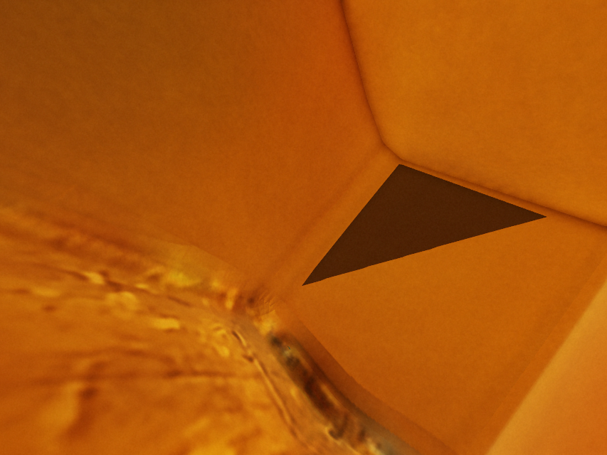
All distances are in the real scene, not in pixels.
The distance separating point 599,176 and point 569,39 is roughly 10.3cm.
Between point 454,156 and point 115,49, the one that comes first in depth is point 115,49.
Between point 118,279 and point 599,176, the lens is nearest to point 118,279.
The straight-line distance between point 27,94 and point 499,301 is 34.2cm.
